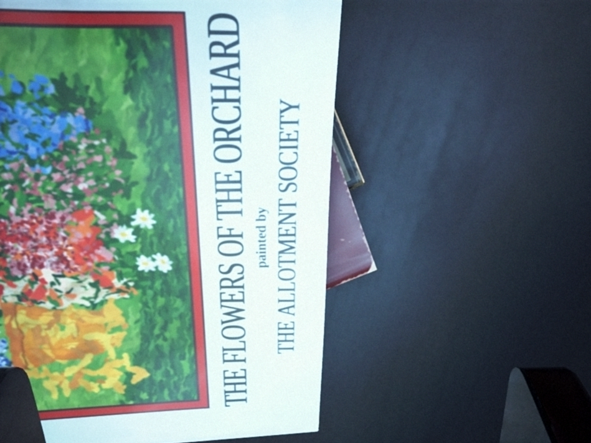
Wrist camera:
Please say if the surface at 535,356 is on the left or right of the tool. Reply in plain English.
Relative to the end effector, the surface at 535,356 falls on the right.

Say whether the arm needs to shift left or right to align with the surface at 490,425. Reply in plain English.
In the photo, the surface at 490,425 is found to the right of the gripper.

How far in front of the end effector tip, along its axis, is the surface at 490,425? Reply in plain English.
The along-axis distance from the fingertips to the surface at 490,425 works out to 13.3 centimeters.

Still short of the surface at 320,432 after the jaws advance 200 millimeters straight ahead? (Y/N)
N

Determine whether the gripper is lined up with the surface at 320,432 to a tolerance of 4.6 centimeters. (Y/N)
N

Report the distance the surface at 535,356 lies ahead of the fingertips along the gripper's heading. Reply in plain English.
Projected onto the approach axis, the distance from the fingertips to the surface at 535,356 comes to 13.5 centimeters.

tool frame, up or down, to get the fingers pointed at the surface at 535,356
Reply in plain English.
In the end effector's frame, the vertical direction toward the surface at 535,356 is down.

